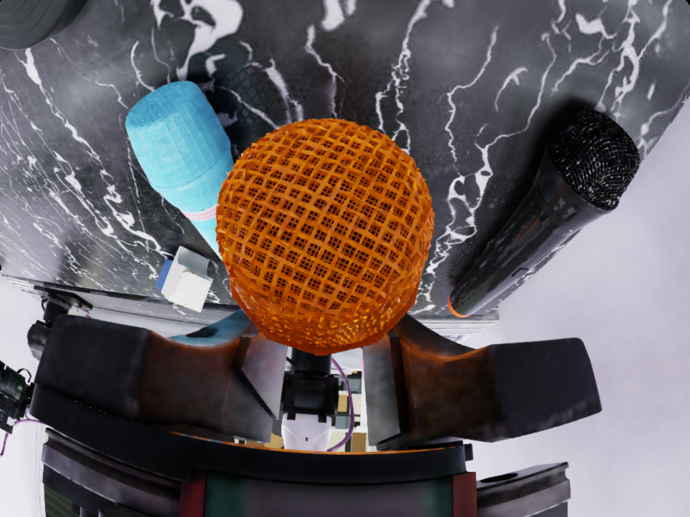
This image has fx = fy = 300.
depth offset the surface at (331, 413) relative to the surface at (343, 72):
22.9 centimeters
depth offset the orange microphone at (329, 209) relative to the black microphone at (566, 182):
-6.3 centimeters
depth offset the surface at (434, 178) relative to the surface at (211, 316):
-28.2 centimeters
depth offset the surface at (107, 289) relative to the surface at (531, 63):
28.6 centimeters
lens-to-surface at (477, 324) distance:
43.7 centimeters
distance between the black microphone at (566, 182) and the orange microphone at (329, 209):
12.6 centimeters
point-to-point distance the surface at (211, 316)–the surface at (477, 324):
43.3 centimeters
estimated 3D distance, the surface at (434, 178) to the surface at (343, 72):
8.5 centimeters
